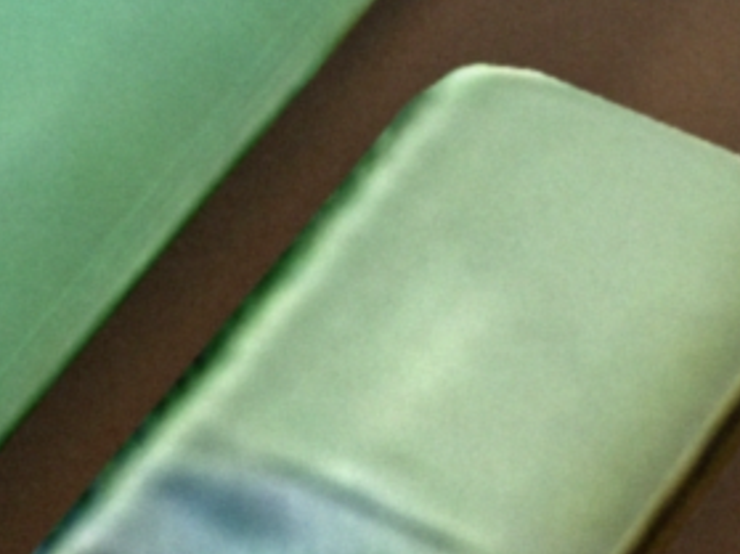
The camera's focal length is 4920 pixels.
How far from the camera would you say pixel (x=452, y=311) is, in cm? roughly 63.7 cm
Estimate depth: pixel (x=152, y=547). (in cm) roughly 61.3 cm
Tell me how far it is between pixel (x=452, y=311) and pixel (x=720, y=422). (in cm) roughly 3.8 cm
Judging from the image, how far is pixel (x=523, y=393) from pixel (x=123, y=454), in cm? roughly 5.2 cm
